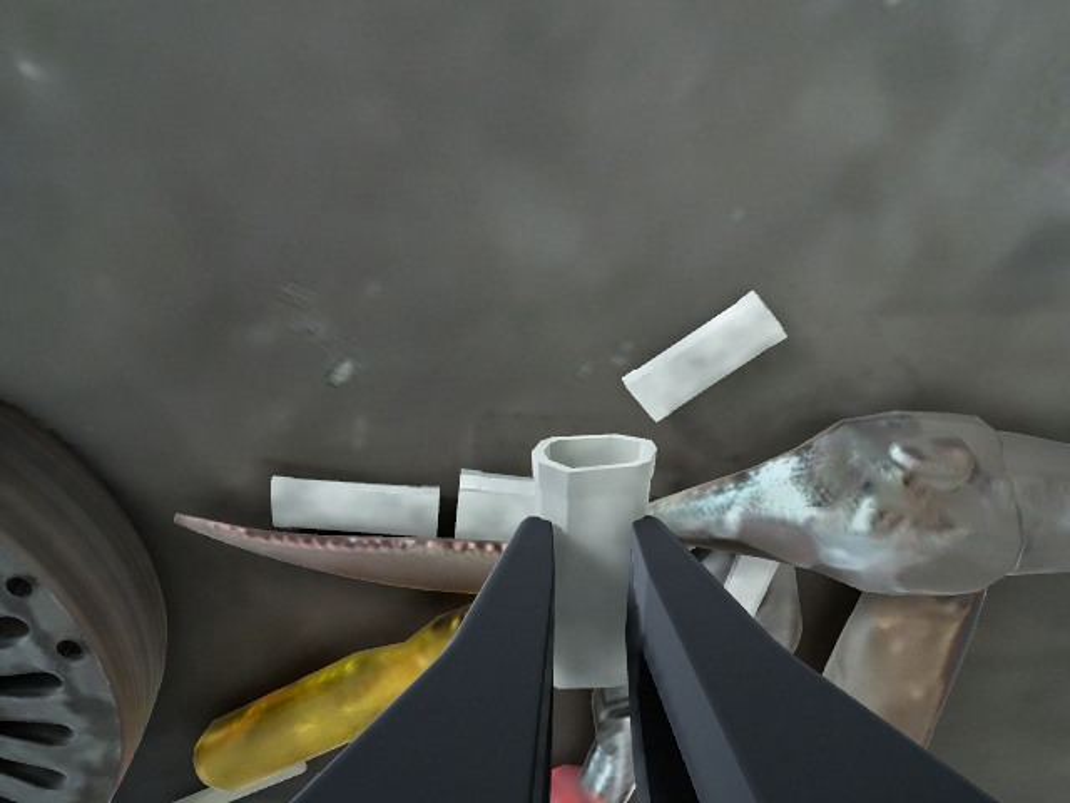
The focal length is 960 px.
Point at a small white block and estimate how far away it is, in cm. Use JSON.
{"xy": [316, 506], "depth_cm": 18.7}
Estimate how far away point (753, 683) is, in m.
0.067
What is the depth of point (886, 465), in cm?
16.1
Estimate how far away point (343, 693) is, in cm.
19.8
